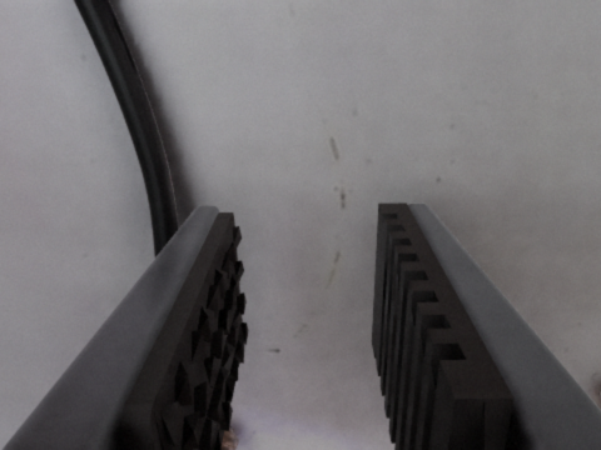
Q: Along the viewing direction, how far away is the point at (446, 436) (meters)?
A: I'd estimate 0.033 meters.
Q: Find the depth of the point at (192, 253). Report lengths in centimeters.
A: 5.3 centimeters or so.
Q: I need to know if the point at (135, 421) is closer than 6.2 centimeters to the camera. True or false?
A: true
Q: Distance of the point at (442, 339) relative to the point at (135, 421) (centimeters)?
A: Roughly 2.3 centimeters in a straight line.
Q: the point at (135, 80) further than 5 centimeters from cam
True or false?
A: true
